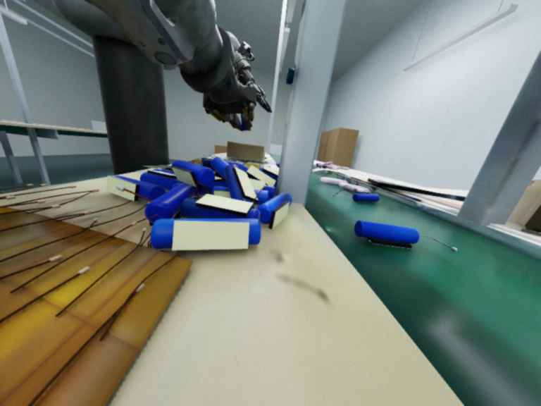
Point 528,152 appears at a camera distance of 0.236 metres.
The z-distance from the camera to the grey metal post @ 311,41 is 0.183 metres.
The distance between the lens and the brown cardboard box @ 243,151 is 0.705 metres.
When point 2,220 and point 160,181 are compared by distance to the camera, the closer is point 2,220.
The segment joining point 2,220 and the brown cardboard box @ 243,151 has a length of 0.645 metres.
